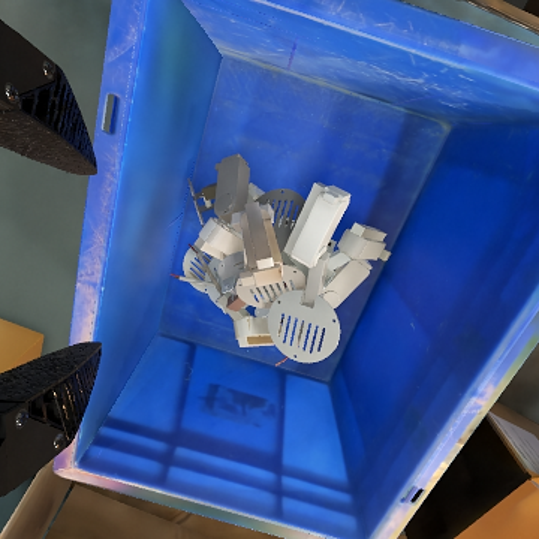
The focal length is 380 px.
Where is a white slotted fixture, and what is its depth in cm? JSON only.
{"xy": [309, 250], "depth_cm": 33.8}
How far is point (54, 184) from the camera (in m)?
0.463
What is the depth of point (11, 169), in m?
0.460
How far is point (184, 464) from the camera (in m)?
0.359
